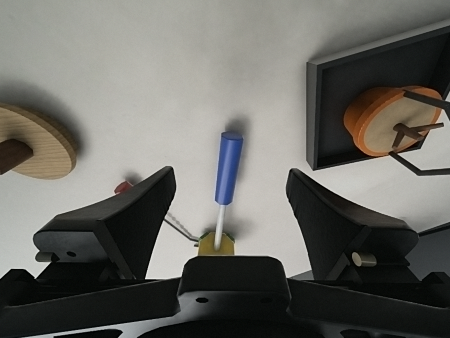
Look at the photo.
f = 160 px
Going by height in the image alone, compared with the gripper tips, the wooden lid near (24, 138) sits higher.
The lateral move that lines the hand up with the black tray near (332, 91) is 8.9cm right.
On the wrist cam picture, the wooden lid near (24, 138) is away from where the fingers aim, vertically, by 1.9cm up.
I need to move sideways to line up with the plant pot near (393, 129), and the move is 12.7cm right.
